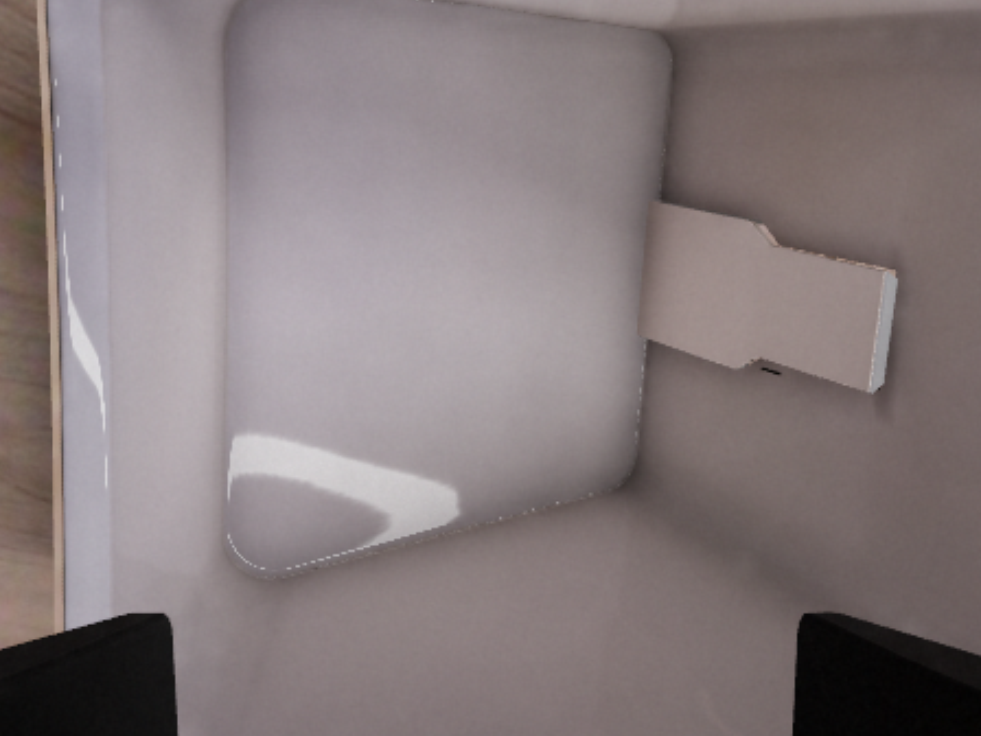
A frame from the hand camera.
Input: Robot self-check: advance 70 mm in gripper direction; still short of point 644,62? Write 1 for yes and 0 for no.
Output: 1
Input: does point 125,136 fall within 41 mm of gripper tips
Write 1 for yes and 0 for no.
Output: 0
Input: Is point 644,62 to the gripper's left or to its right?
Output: Right.
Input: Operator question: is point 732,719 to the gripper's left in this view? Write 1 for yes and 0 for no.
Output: 0
